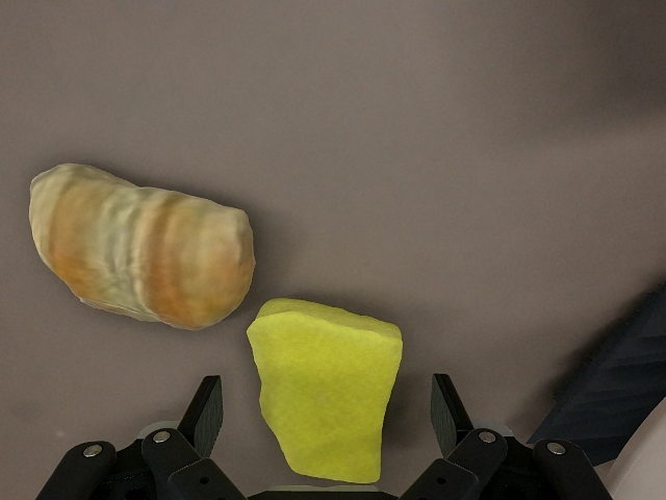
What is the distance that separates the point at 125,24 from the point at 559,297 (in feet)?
0.685

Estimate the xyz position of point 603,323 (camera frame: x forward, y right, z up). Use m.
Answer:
(0.203, 0.119, -0.032)

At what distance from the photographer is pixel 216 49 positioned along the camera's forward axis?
0.582ft

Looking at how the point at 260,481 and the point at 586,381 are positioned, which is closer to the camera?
the point at 586,381

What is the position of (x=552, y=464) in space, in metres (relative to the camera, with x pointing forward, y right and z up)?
(0.128, 0.061, -0.060)

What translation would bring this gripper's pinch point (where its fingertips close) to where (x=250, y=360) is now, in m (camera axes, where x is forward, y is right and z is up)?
(0.010, -0.035, 0.006)

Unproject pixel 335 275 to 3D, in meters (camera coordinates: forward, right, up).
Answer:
(0.199, 0.001, -0.011)

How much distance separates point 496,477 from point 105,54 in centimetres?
20.2

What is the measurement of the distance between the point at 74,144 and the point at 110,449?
0.121 m

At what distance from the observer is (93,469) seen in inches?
5.02

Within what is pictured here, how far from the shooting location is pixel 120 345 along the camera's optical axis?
0.209 meters

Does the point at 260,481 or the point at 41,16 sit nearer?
the point at 41,16

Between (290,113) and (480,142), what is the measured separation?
77 mm

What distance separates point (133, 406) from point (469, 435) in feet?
0.513

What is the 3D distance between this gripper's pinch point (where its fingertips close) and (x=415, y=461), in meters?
0.067

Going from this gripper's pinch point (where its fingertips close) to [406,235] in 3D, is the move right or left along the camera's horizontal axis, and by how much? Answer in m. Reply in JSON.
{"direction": "right", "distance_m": 0.034}

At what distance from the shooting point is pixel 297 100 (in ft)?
0.596

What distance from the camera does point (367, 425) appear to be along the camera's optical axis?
0.187 meters

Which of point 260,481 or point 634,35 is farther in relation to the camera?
point 260,481

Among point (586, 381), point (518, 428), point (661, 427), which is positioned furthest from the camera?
point (518, 428)

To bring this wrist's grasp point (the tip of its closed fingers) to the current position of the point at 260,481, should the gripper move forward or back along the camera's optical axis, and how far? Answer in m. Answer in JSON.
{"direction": "forward", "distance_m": 0.027}

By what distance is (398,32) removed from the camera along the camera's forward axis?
0.175 m

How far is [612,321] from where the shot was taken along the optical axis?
203mm

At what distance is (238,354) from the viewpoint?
8.25 inches

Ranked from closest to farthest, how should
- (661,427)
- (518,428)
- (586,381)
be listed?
1. (661,427)
2. (586,381)
3. (518,428)

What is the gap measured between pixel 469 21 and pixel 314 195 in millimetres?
89

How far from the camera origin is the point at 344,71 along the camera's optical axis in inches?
7.04
